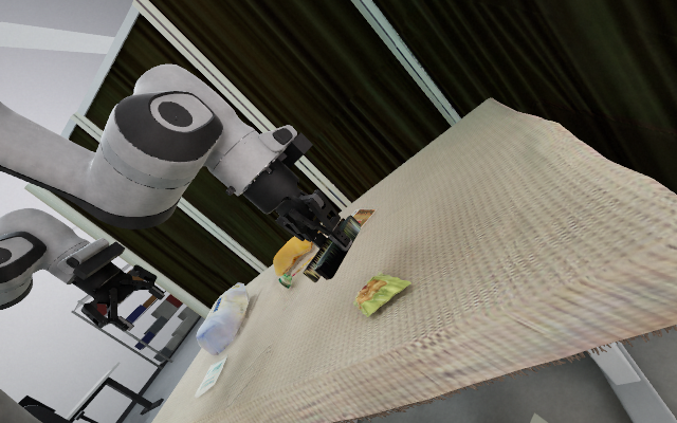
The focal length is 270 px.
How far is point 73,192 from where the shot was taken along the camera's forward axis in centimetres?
31.0

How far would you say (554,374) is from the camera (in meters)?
0.767

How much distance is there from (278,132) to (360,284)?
0.965ft

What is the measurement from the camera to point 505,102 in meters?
0.809

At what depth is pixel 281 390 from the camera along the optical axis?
1.447ft

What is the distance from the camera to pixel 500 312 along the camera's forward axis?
0.865 feet

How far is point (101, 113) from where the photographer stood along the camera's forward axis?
119.5 centimetres

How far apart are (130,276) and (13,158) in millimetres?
477

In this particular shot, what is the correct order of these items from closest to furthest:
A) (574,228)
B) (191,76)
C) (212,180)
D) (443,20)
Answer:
(574,228), (191,76), (443,20), (212,180)

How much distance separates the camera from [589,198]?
278mm

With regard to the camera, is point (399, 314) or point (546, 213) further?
point (399, 314)

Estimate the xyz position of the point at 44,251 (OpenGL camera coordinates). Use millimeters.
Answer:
(-597, -81, -557)

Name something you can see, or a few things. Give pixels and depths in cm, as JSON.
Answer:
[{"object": "green snack wrapper", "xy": [377, 295], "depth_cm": 39.4}, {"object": "black elongated block", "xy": [326, 259], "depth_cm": 40.6}, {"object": "tissue pack", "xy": [219, 318], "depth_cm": 82.2}]

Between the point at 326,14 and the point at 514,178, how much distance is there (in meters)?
0.843

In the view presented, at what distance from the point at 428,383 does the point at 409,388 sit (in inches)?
1.04

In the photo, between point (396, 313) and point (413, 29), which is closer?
point (396, 313)

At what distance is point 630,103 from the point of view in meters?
0.621

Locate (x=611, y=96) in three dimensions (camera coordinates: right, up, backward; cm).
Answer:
(63.4, 26.6, -63.4)
